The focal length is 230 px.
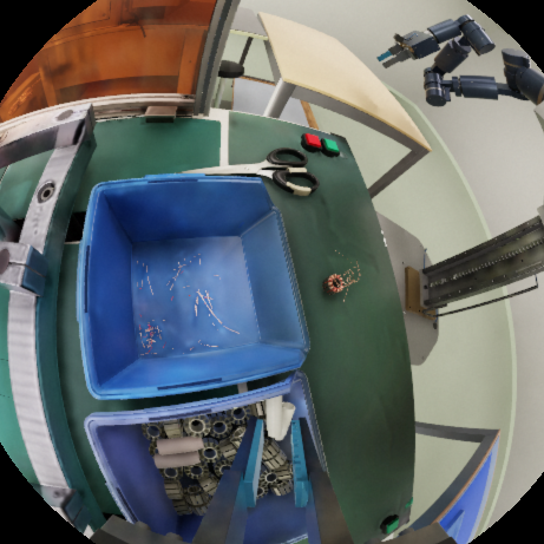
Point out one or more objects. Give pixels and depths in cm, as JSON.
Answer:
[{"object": "white sleeve", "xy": [272, 406], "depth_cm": 13.0}, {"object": "blue bin", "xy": [217, 221], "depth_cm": 16.6}, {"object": "scissors", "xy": [275, 162], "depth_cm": 22.4}, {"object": "loose core", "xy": [196, 496], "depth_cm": 9.7}]

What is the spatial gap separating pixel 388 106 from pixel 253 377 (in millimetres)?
916

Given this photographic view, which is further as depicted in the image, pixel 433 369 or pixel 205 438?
pixel 433 369

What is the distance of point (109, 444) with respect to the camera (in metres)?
0.07

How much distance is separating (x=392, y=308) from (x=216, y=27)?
0.35 metres

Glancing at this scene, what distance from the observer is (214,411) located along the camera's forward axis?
0.305ft

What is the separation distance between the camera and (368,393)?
187 mm

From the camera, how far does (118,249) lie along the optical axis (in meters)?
0.13

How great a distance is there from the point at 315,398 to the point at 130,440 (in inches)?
5.76

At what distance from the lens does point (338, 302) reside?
20.6 cm

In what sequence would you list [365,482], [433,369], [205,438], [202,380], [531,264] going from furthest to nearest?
[433,369]
[531,264]
[365,482]
[205,438]
[202,380]

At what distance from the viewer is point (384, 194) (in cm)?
153.3

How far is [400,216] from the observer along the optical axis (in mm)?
1522

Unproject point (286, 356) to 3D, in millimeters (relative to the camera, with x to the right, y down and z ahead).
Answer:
(8, 48, 121)

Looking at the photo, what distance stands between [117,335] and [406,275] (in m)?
0.84

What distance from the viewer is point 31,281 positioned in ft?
0.24

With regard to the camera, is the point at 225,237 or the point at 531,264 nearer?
the point at 225,237

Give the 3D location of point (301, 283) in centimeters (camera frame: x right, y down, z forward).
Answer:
(2.6, 1.0, 19.9)
